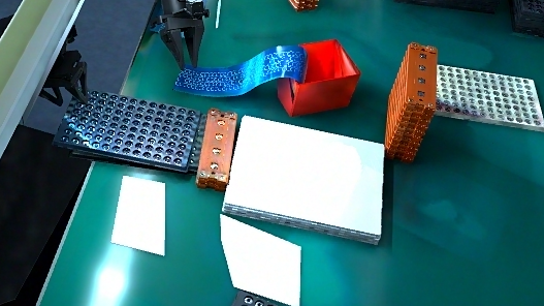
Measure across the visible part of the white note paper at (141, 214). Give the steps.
Real span ≈ 9.0 cm
Opposite edges: (116, 210), (165, 219)
Span in pixels = √((165 − 116)² + (219 − 210)²) = 50 px
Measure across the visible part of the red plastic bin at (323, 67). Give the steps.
Real span ≈ 17.1 cm
Opposite edges: (277, 84), (358, 69)
Span in pixels = √((358 − 277)² + (84 − 69)²) = 82 px
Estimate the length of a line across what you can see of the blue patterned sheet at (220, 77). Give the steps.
Real span ≈ 28.8 cm
Opposite edges: (173, 86), (307, 61)
Span in pixels = √((307 − 173)² + (86 − 61)²) = 136 px
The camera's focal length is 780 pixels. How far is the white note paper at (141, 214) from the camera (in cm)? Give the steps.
Distance from the camera = focal length × real span ÷ span in pixels = 780 × 9.0 ÷ 50 = 140.4 cm
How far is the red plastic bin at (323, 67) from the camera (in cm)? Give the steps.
Distance from the camera = focal length × real span ÷ span in pixels = 780 × 17.1 ÷ 82 = 162.7 cm
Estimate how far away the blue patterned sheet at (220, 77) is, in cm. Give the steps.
Distance from the camera = focal length × real span ÷ span in pixels = 780 × 28.8 ÷ 136 = 165.2 cm
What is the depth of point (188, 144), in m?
1.520
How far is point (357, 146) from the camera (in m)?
1.581
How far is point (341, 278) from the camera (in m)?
1.391
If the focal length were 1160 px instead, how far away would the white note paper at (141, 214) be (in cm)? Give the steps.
Distance from the camera = focal length × real span ÷ span in pixels = 1160 × 9.0 ÷ 50 = 208.8 cm
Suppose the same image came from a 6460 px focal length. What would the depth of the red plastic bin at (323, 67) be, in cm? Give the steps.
Distance from the camera = focal length × real span ÷ span in pixels = 6460 × 17.1 ÷ 82 = 1347.1 cm
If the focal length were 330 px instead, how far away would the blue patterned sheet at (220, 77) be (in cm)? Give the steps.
Distance from the camera = focal length × real span ÷ span in pixels = 330 × 28.8 ÷ 136 = 69.9 cm
